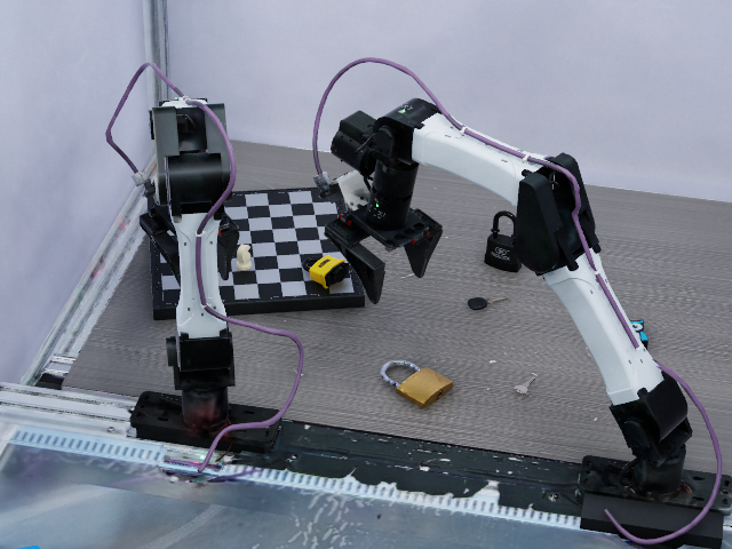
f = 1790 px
Tell me the distance from the camera to the yellow padlock at (321, 269). (in metres) Just the number.

2.69

How much is the distance from the brass padlock at (423, 389) to the black padlock at (500, 253)? (in metres) Just the number.

0.34

Is the brass padlock at (423, 389) in front of pixel (694, 119), as seen from the camera? True or false?

True

Of pixel (356, 214) and pixel (715, 243), which lies nearer to the camera?

pixel (356, 214)

Which is at less depth: the black padlock at (500, 253) or pixel (230, 518)?

pixel (230, 518)

